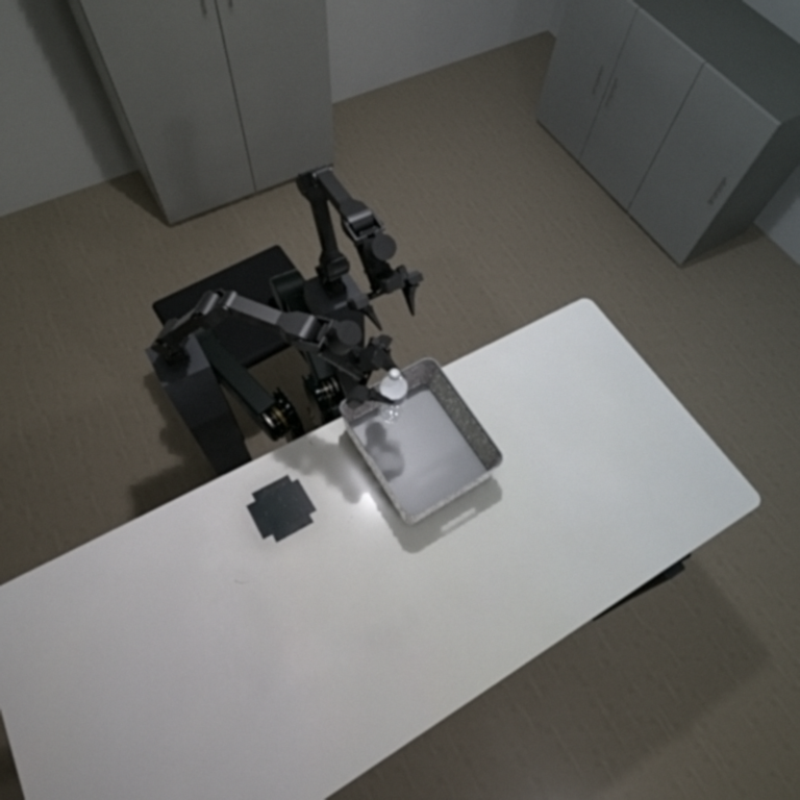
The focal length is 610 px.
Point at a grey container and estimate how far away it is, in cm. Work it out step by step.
Pixel: (414, 465)
Edges: (370, 468), (468, 405)
Span in the image = sqrt((468 - 370)**2 + (468 - 405)**2) = 117 px
Actual span ~ 29.8 cm
Depth = focal length * actual span / span in the image = 610 * 29.8 / 117 = 155.4 cm
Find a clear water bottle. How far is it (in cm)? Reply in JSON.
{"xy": [395, 410], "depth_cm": 146.9}
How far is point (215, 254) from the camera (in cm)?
292.9
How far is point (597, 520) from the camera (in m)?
1.578
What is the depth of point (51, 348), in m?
2.655
